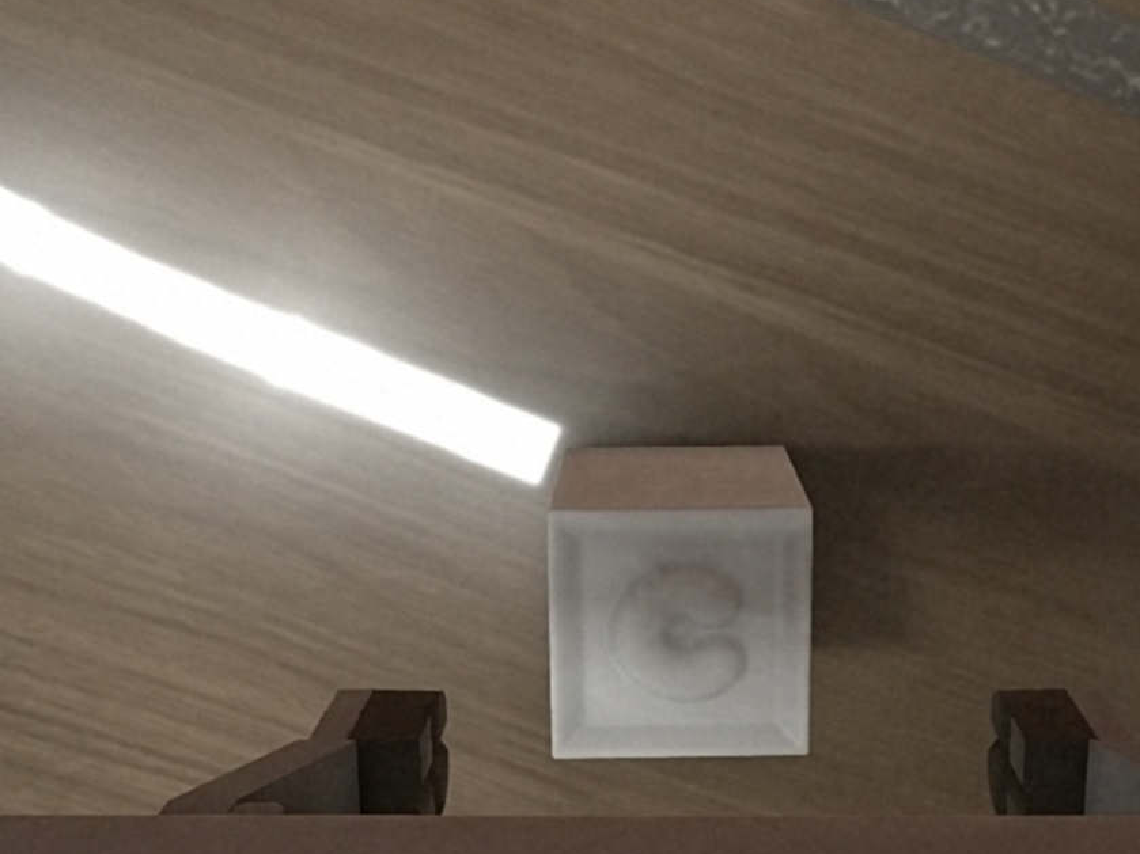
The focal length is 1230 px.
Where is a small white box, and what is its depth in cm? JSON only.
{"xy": [656, 670], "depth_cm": 24.0}
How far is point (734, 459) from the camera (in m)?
0.273
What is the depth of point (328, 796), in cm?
15.5
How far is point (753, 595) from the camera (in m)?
0.240
